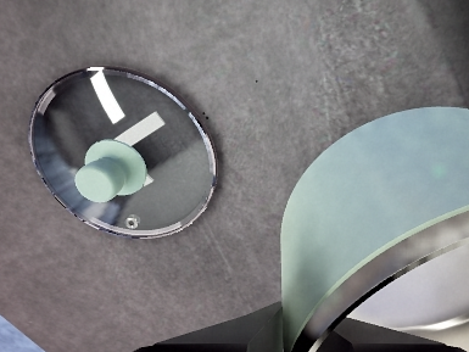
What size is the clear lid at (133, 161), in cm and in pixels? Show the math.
Physical size ≈ 15.6 cm
Edges: (53, 81), (193, 221)
Size in the image = sqrt((193 - 53)^2 + (221 - 81)^2) = 198 px
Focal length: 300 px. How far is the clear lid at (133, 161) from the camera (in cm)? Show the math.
Distance = focal length * physical size / size in the image = 300 * 15.6 / 198 = 23.6 cm
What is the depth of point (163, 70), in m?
0.228
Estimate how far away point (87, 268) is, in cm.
30.8
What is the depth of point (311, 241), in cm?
11.3
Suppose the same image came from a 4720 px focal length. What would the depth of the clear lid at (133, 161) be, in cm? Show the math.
Distance = focal length * physical size / size in the image = 4720 * 15.6 / 198 = 371.9 cm
